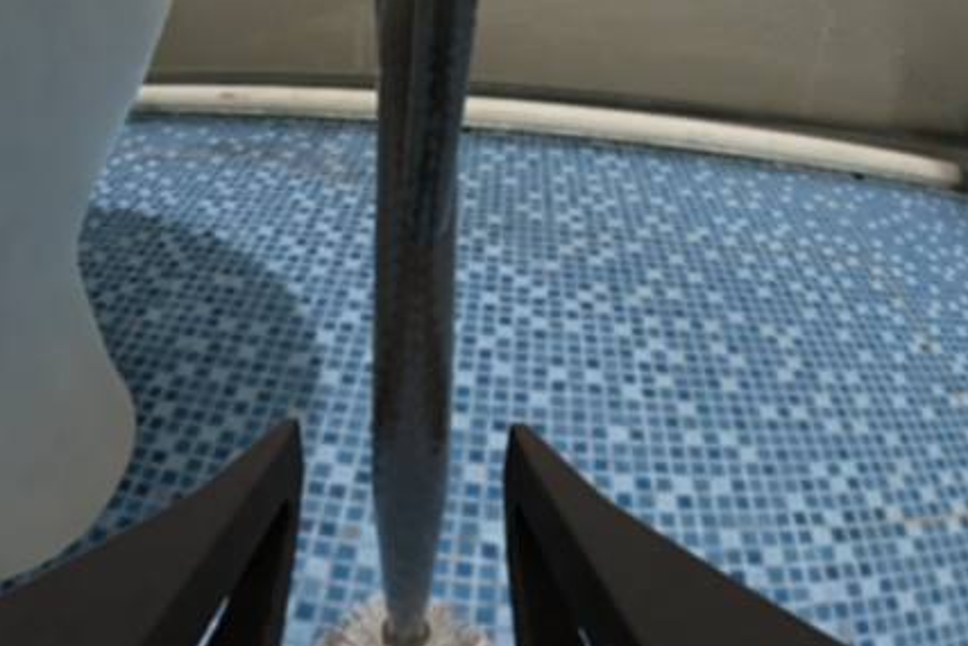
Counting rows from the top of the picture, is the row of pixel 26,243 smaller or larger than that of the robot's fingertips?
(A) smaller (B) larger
(A) smaller

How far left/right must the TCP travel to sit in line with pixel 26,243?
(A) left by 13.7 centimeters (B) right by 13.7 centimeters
(A) left by 13.7 centimeters

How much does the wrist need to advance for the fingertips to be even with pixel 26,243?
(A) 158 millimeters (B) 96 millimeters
(B) 96 millimeters

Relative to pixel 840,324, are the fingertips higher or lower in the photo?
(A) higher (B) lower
(B) lower

